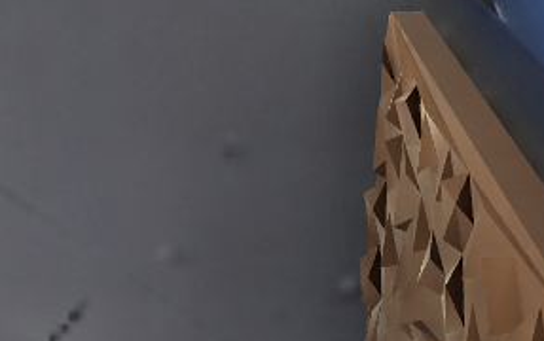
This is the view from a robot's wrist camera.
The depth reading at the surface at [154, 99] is 10.3 cm.
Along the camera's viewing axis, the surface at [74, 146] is 10.4 cm out.
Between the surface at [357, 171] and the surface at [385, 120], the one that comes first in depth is the surface at [385, 120].
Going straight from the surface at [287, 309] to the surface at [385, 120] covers 3.3 cm.
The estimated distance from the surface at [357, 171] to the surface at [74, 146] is 2.3 cm.
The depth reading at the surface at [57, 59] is 10.1 cm.
